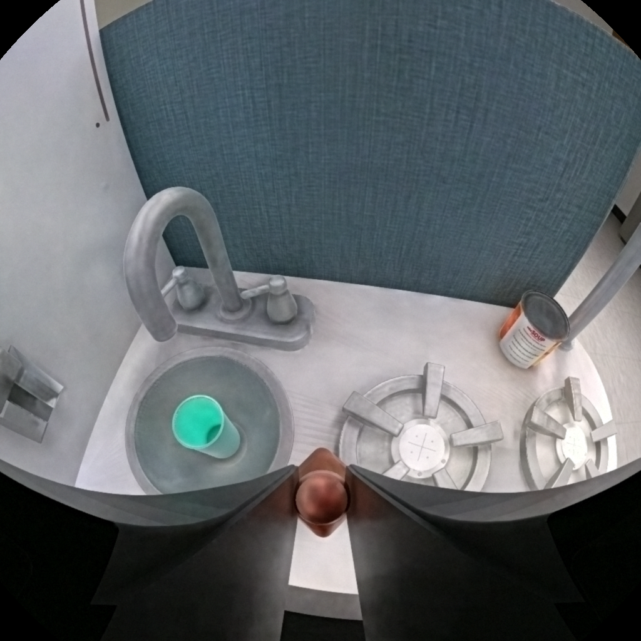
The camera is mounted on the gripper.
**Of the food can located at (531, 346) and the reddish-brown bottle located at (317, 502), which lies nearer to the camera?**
The reddish-brown bottle

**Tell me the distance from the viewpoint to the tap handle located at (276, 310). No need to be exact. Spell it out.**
Twenty-five centimetres

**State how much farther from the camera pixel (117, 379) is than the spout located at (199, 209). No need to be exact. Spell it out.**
Seven centimetres

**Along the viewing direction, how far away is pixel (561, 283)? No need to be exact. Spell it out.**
Twenty-four centimetres

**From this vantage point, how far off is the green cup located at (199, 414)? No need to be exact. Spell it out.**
Twenty-four centimetres

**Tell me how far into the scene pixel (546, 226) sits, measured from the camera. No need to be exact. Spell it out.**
Twenty centimetres

